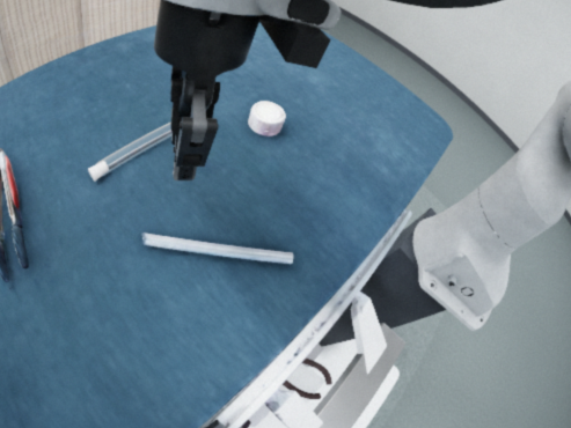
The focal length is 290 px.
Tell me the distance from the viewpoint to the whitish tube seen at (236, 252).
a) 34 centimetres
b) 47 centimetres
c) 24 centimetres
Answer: a
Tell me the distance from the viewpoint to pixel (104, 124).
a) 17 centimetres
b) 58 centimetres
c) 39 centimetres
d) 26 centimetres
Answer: c
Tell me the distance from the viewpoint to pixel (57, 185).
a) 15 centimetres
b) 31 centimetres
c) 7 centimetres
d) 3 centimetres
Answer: b
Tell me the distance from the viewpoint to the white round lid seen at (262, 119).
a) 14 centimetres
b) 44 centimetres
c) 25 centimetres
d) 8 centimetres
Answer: b
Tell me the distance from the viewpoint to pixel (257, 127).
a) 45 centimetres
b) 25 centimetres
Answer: a
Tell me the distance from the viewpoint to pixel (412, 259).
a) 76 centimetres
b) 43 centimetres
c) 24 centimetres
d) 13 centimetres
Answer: b
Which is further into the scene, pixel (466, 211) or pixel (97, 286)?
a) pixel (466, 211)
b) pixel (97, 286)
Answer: a
